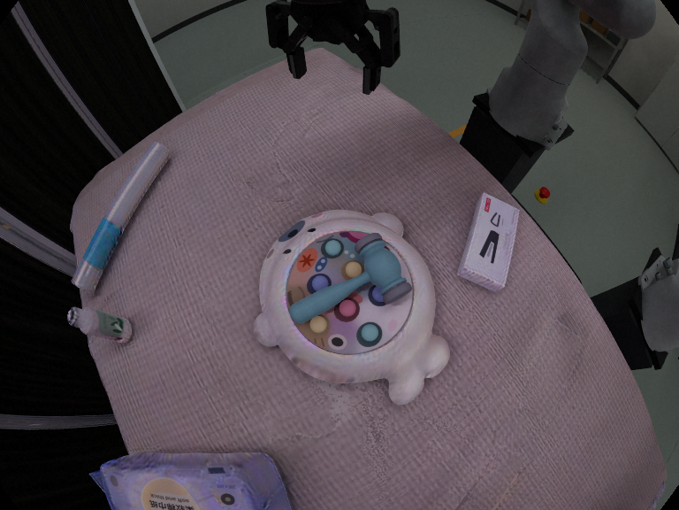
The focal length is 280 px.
**Please determine whether the white stapler box located at (492, 222) is closer to the camera than the clear tube located at (146, 171).
(a) Yes
(b) No**
(a)

**Not the pixel distance, the real one: how far is pixel (534, 137) from the small white bottle located at (110, 323)?
(a) 40.6 centimeters
(b) 76.6 centimeters
(c) 144.5 centimeters**
(b)

**Please give distance of the clear tube located at (146, 171) from pixel (356, 361).
(a) 31.9 centimeters
(b) 45.5 centimeters**
(b)

**I need the actual distance from the white stapler box located at (492, 222) to the teal toy hammer located at (393, 286), not the on-screen one.
(a) 11.1 centimeters
(b) 33.4 centimeters
(c) 19.2 centimeters**
(c)

**The teal toy hammer located at (393, 286) further away than pixel (553, 81)?
(a) Yes
(b) No**
(b)

